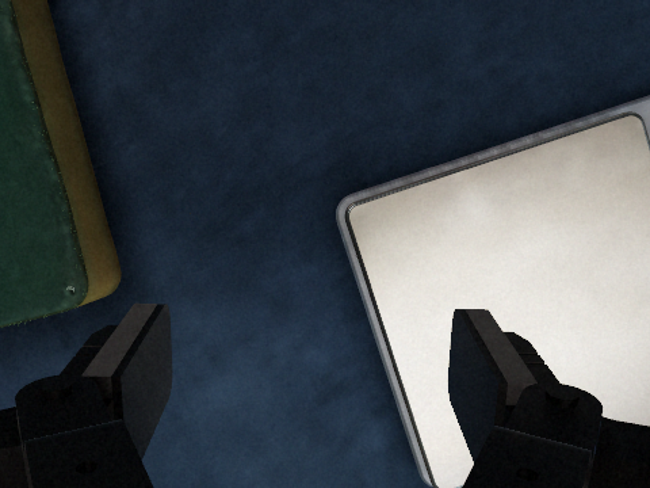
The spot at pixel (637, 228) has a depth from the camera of 217 mm.
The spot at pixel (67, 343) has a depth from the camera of 236 mm.
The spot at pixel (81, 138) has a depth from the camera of 226 mm.
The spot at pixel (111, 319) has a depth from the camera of 235 mm.
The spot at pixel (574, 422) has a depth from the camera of 101 mm.
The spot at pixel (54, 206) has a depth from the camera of 203 mm.
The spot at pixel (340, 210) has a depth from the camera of 223 mm.
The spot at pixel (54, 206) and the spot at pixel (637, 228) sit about 179 mm from each other.
